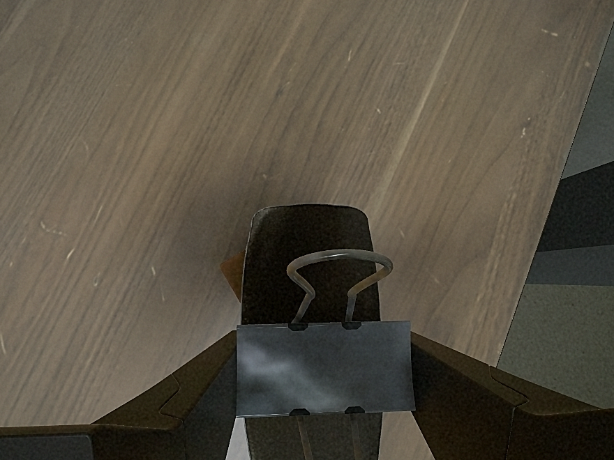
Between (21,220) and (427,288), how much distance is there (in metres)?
0.265

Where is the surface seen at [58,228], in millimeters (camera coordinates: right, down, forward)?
(-159, -1, 189)

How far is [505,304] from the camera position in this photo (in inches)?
8.05

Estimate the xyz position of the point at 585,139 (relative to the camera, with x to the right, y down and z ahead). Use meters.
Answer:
(0.856, -0.279, 0.978)

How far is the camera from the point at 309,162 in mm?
209

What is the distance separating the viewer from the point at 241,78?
21.5 centimetres

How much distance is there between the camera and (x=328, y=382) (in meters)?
0.086

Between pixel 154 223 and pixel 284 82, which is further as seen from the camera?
pixel 284 82

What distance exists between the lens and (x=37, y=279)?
0.183 m

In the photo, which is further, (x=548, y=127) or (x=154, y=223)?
(x=548, y=127)

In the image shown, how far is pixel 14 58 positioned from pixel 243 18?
0.523 ft

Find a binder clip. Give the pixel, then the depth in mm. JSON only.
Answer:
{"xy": [341, 351], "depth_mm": 88}

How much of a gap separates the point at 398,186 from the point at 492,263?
80 mm

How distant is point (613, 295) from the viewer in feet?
3.722

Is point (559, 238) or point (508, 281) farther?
point (559, 238)

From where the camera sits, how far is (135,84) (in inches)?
8.20

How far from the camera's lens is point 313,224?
0.438 ft

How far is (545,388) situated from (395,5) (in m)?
0.263
